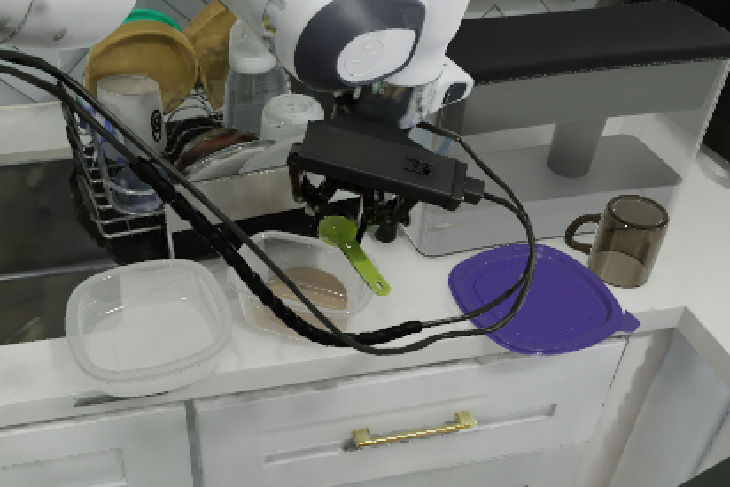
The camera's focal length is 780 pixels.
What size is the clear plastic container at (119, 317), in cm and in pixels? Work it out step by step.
Physical span ≈ 17.0 cm
Opposite edges: (69, 347), (230, 307)
Apparent span = √((230 - 69)² + (347 - 307)²) = 166 px
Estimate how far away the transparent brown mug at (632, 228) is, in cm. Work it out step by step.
Physical span ≈ 10.8 cm
Opposite edges: (591, 270), (658, 203)
Apparent span = √((658 - 591)² + (270 - 203)²) = 95 px
Distance = focal length × physical span / apparent span = 780 × 10.8 / 95 = 88.7 cm
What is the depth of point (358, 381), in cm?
89.6
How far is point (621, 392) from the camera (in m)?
1.023
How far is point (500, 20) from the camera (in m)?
0.919
